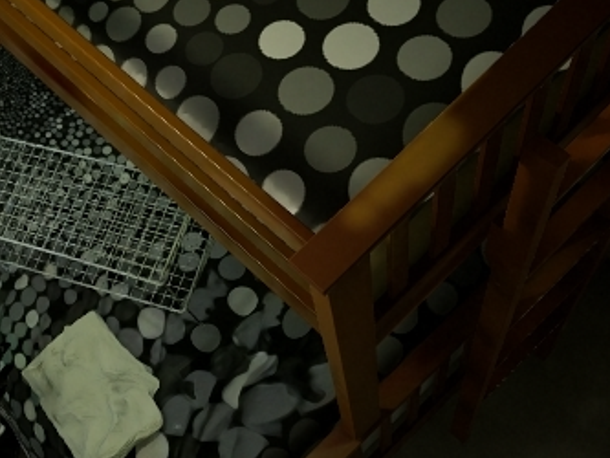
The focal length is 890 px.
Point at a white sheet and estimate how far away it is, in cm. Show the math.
Position in the image: (94, 380)
Edges: (57, 431), (136, 359)
Size in pixels = √((136 − 57)² + (431 − 359)²) = 107 px
Real size ≈ 27.3 cm
Depth = focal length × real size / size in pixels = 890 × 27.3 / 107 = 227.1 cm
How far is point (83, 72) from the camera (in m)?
1.498
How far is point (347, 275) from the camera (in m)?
1.110
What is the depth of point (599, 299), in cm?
284.7
